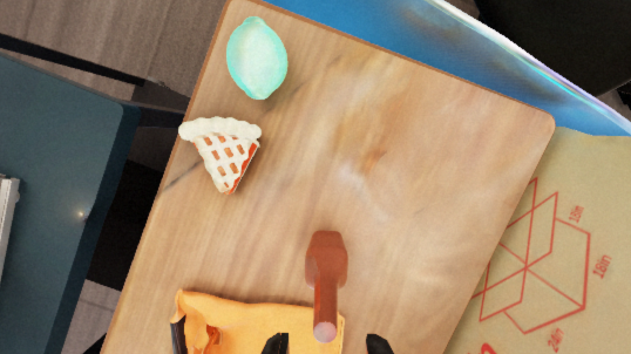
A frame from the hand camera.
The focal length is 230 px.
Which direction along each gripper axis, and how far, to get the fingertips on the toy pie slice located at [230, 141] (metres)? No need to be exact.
Left: 0.09 metres, up: 0.11 metres, forward: 0.09 metres.
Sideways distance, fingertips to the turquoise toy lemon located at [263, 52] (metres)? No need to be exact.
Left: 0.05 metres.
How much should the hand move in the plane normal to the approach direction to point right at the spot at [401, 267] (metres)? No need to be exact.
Right: 0.07 metres, down: 0.02 metres.
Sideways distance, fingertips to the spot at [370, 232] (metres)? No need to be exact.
Right: 0.04 metres.
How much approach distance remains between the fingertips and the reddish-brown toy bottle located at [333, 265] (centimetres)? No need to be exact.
6 centimetres.
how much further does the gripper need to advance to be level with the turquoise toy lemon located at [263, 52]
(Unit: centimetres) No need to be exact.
6 centimetres.
